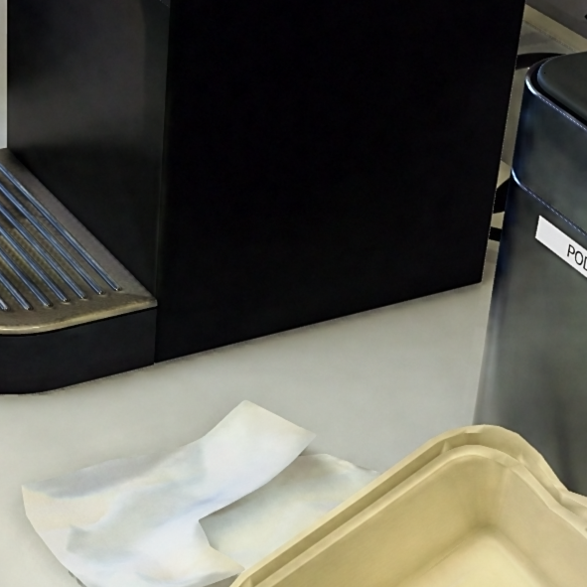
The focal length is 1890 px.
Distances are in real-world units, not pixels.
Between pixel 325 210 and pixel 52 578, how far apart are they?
0.282 m

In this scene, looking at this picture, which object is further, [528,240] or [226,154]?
[226,154]

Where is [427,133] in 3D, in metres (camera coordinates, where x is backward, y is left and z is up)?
(-1.069, -0.076, 0.090)

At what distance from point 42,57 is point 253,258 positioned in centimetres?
17.5

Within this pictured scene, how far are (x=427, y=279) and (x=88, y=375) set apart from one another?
22.3 centimetres

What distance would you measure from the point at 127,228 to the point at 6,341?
0.317 feet

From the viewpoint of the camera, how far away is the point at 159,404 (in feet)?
3.327

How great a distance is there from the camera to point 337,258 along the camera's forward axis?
107.9cm

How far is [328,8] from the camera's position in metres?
0.989

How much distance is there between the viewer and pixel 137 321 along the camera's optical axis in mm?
1023

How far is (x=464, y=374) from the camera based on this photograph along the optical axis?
1065mm

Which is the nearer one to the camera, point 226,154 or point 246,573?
point 246,573

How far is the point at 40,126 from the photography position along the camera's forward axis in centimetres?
111.4

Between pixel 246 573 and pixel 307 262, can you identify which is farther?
pixel 307 262

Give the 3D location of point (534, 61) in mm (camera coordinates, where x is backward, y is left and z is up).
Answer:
(-1114, -142, 136)

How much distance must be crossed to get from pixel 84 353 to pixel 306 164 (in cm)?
15.8

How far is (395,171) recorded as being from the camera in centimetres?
107.1

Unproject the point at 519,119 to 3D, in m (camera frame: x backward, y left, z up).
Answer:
(-0.899, -0.107, 0.082)

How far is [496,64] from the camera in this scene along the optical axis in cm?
107.1

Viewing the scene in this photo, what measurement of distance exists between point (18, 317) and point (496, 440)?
1.040ft

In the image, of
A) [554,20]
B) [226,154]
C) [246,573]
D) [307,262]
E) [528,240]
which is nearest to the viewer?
[246,573]

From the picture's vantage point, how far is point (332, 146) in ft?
3.401

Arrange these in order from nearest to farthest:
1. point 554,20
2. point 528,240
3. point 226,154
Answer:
point 528,240, point 226,154, point 554,20
